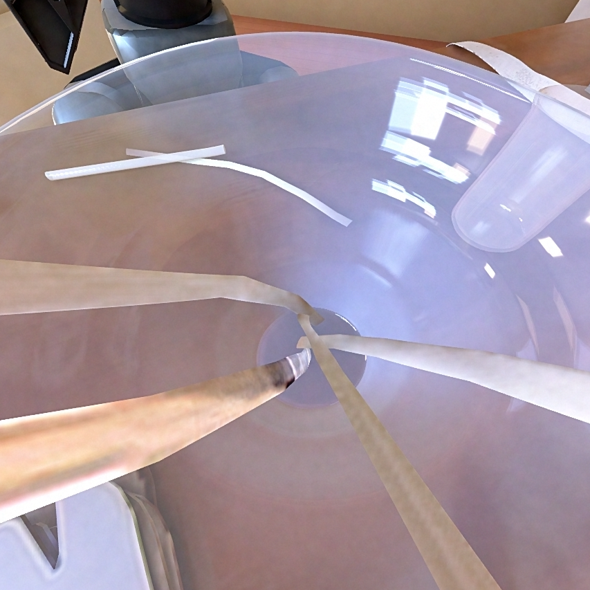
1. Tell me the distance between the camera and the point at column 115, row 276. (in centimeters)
2.2 cm
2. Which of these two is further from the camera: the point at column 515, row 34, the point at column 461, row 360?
the point at column 515, row 34
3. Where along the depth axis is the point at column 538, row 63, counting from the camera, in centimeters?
27.2 cm
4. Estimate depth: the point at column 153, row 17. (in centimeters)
25.3 cm
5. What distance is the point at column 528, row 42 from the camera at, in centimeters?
30.4 cm
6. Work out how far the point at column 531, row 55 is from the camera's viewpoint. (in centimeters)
28.3 cm
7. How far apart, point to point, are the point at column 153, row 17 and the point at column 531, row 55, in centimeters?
43.6 cm
